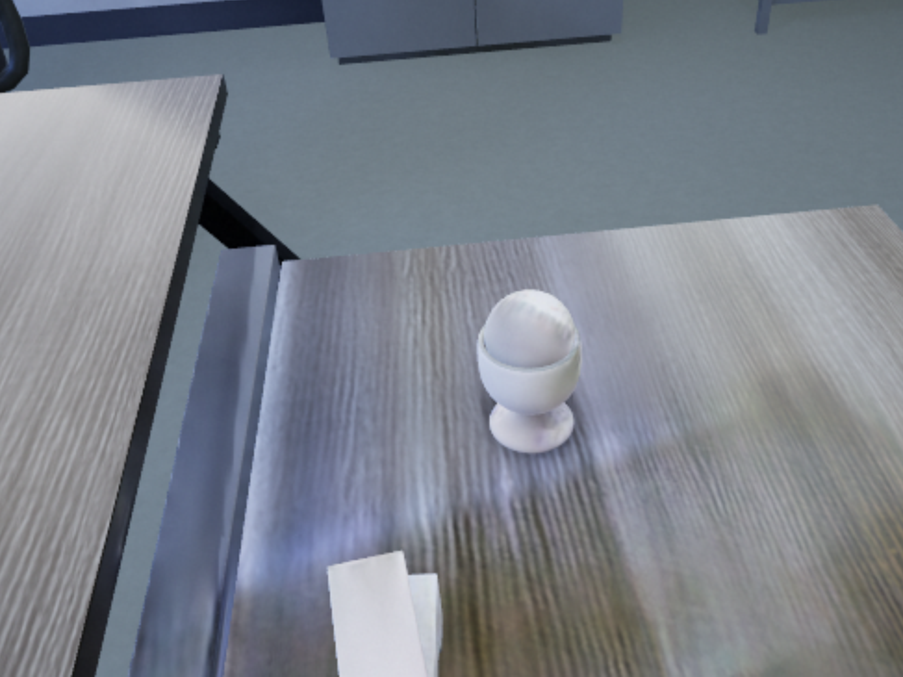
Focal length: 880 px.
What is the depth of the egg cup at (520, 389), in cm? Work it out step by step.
Actual size ~ 4.1 cm
Endpoints: (486, 389), (574, 390)
Size in pixels = sqrt((574 - 486)**2 + (390 - 389)**2) = 88 px
Distance from the camera = focal length * actual size / size in pixels = 880 * 4.1 / 88 = 41.0 cm
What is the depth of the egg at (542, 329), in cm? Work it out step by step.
Actual size ~ 4.0 cm
Endpoints: (485, 329), (574, 329)
Size in pixels = 574 - 485 = 89 px
Distance from the camera = focal length * actual size / size in pixels = 880 * 4.0 / 89 = 39.6 cm
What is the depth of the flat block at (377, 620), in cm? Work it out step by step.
Actual size ~ 2.9 cm
Endpoints: (333, 629), (415, 613)
Size in pixels = sqrt((415 - 333)**2 + (629 - 613)**2) = 84 px
Distance from the camera = focal length * actual size / size in pixels = 880 * 2.9 / 84 = 30.4 cm
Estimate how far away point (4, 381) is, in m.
0.293
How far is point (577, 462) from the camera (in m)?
0.423
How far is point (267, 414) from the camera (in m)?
0.461
